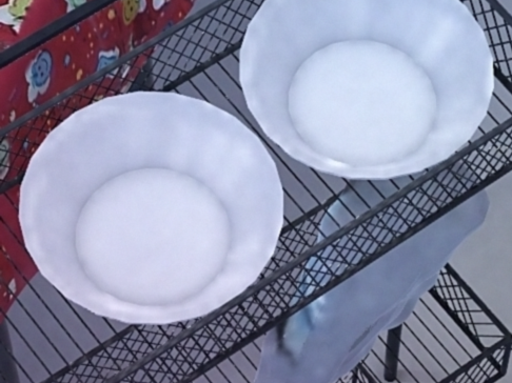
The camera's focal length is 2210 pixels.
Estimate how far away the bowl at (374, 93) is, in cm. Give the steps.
True size ~ 15.8 cm
Opposite edges: (240, 71), (492, 71)
Size in pixels = 492 - 240 = 252 px
Depth = focal length * true size / size in pixels = 2210 * 15.8 / 252 = 138.6 cm
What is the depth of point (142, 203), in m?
1.373
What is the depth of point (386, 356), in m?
2.217
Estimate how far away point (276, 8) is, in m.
1.400
